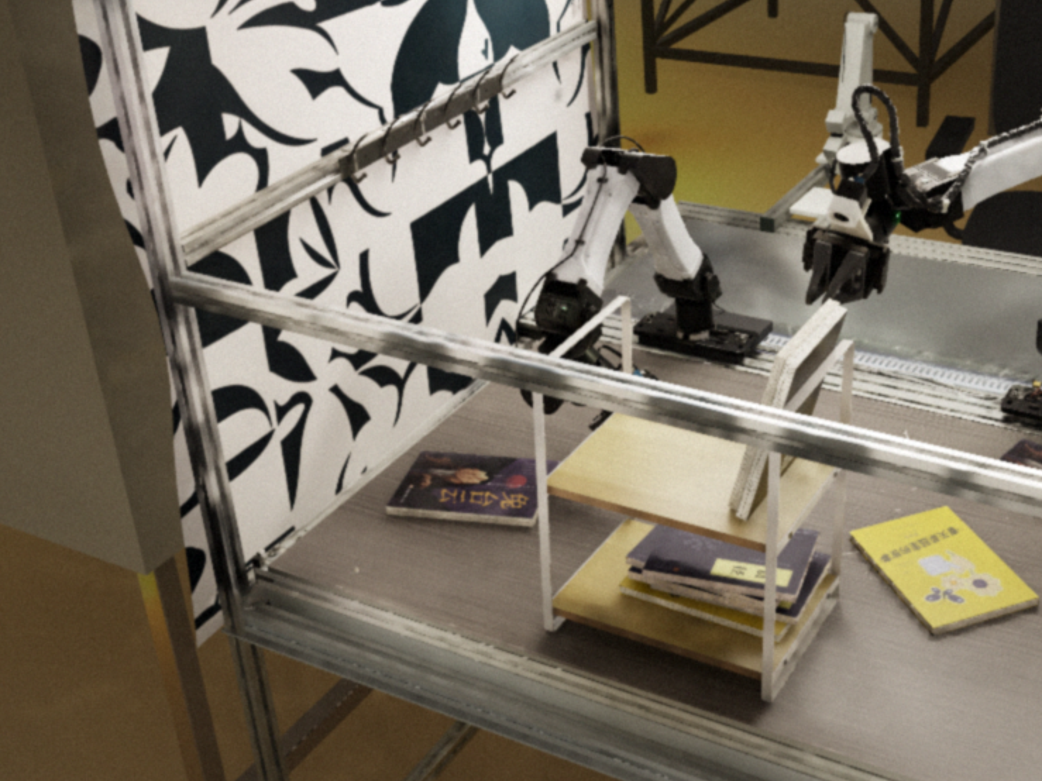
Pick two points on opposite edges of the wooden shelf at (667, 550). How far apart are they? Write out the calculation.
Real span ≈ 37.3 cm
Edge pixels: (538, 518), (838, 593)
Apparent span = √((838 − 538)² + (593 − 518)²) = 309 px
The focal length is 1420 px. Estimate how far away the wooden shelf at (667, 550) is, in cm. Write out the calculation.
Distance = focal length × real span / apparent span = 1420 × 37.3 / 309 = 171.4 cm
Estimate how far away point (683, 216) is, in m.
2.848
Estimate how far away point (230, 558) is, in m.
1.841
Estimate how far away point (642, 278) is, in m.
2.583
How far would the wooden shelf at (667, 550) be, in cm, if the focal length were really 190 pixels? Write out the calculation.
Distance = focal length × real span / apparent span = 190 × 37.3 / 309 = 22.9 cm
